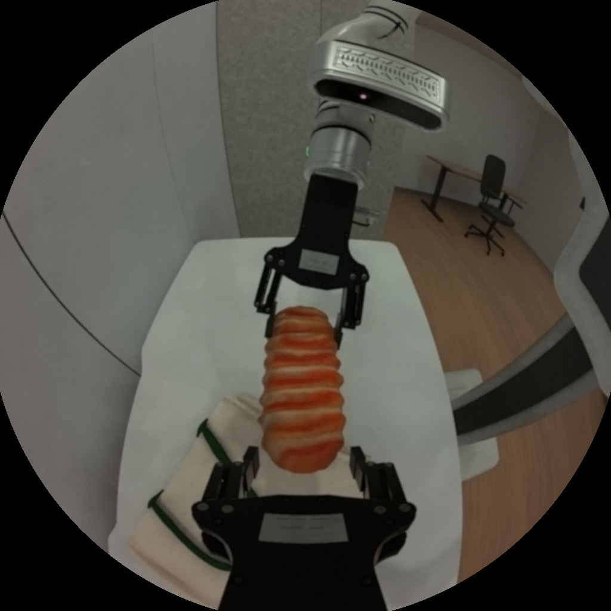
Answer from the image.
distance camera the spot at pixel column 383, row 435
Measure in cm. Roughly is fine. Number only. 28
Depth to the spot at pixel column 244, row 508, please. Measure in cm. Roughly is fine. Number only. 6
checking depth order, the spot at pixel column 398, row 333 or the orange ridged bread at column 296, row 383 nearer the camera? orange ridged bread at column 296, row 383
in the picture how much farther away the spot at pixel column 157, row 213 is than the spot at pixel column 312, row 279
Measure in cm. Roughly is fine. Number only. 21
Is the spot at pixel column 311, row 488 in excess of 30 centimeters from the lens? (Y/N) N.
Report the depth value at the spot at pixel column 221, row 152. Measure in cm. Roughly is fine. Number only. 63
